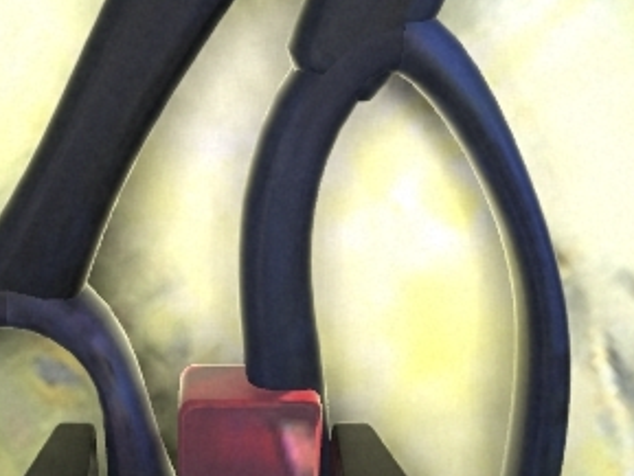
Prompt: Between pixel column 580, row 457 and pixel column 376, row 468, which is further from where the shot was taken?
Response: pixel column 580, row 457

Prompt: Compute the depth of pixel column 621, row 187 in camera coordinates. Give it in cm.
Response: 14.0

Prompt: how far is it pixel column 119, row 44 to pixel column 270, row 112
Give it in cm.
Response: 1.7

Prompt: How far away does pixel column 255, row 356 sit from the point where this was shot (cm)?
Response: 12.3

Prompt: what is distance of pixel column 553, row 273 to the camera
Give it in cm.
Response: 12.3

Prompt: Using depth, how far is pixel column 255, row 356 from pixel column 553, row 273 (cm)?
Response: 3.2

